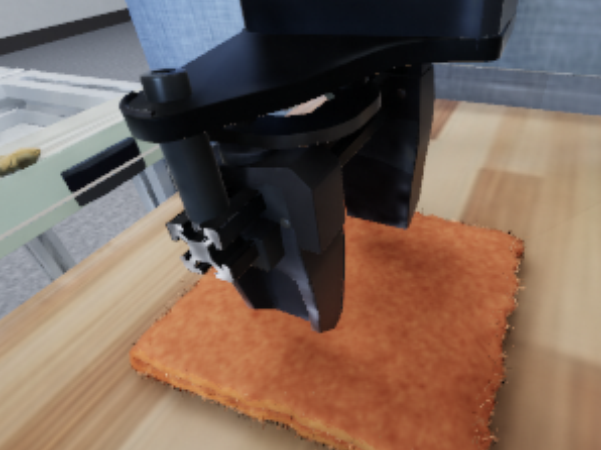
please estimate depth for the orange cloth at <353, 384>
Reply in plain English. Maybe 97 mm.
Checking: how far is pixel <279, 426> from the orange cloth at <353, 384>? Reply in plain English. The distance is about 23 mm.
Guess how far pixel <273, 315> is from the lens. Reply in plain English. Roughly 120 mm from the viewpoint.
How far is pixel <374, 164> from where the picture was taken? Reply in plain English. Looks like 123 mm.
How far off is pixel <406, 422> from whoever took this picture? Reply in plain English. Roughly 88 mm.
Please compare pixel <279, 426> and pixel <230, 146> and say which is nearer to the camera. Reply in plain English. Pixel <230, 146> is the nearer one.
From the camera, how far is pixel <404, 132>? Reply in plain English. Around 112 mm.
